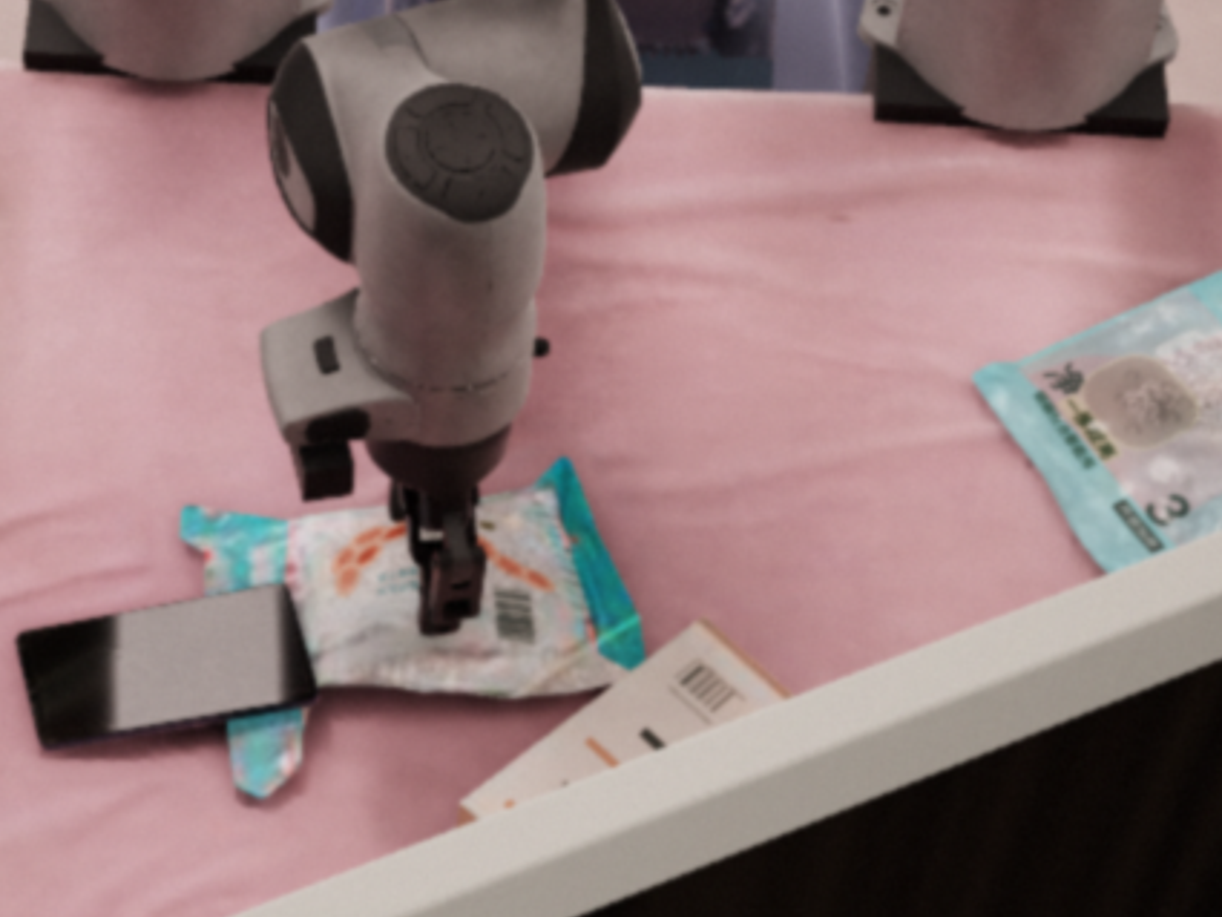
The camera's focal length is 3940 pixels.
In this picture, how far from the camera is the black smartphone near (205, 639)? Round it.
2.1m
